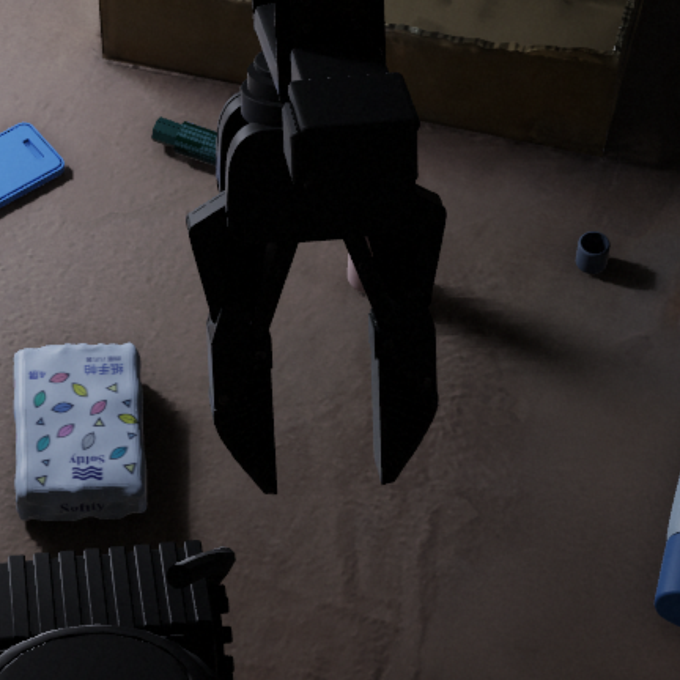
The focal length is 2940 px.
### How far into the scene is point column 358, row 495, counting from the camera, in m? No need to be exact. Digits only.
1.3

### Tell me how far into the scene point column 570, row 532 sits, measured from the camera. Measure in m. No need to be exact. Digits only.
1.3

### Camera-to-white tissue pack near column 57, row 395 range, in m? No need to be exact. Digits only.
1.3

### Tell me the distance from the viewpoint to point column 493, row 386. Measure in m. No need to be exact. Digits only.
1.4

